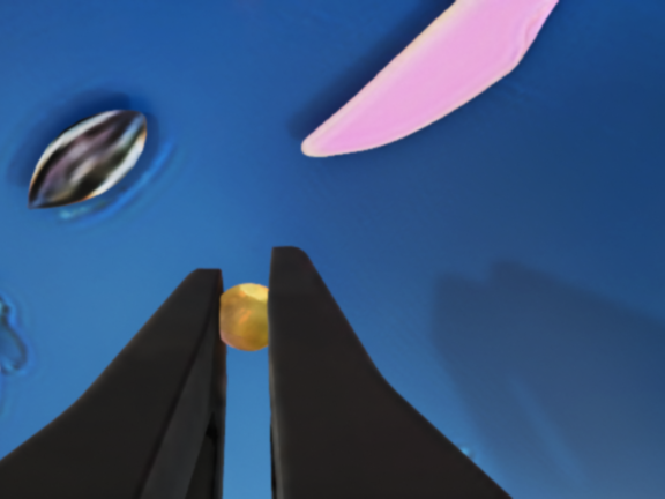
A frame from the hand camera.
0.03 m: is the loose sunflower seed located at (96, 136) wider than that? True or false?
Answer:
false
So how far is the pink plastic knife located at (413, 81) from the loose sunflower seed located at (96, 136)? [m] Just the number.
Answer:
0.045
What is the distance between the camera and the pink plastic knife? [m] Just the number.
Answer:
0.138
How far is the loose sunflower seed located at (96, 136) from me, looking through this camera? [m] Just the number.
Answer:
0.142
